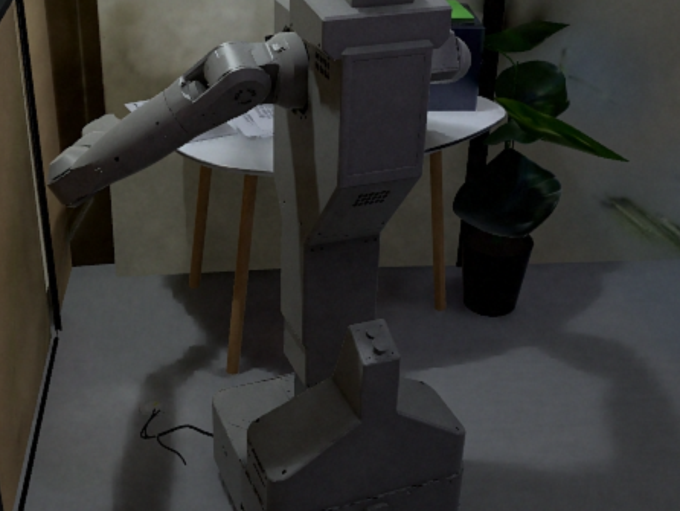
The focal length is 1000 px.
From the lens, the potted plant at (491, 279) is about 3.29 m away.
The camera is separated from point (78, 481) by 2.65 m.
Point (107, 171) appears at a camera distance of 2.03 m.
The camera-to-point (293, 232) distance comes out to 2.23 m.
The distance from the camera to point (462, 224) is 3.57 m.
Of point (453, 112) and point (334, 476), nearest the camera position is point (334, 476).
